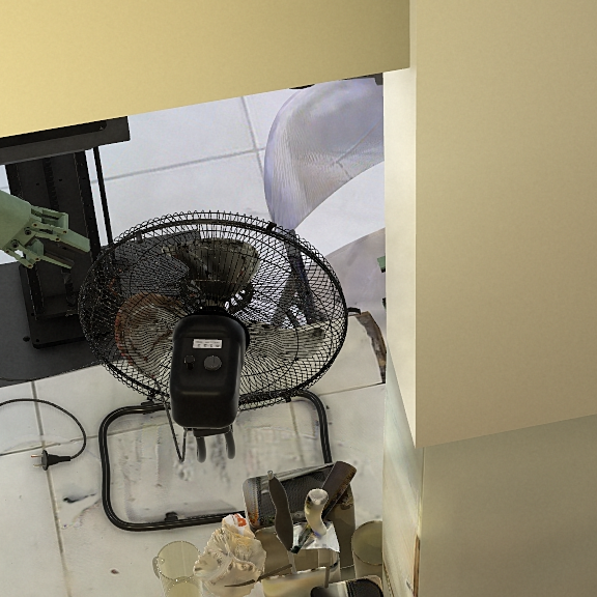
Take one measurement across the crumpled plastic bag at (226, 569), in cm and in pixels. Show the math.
True span ≈ 11.2 cm
Opposite edges: (211, 592), (252, 532)
Span in pixels = sqrt((252 - 211)^2 + (592 - 532)^2) = 73 px
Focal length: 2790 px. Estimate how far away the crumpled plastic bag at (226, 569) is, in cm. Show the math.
Depth = focal length * true span / span in pixels = 2790 * 11.2 / 73 = 428.1 cm
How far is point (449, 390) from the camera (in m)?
3.52
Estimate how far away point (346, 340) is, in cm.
460.2
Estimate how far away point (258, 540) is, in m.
4.13
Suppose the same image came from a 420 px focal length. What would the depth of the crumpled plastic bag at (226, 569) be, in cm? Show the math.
Depth = focal length * true span / span in pixels = 420 * 11.2 / 73 = 64.4 cm
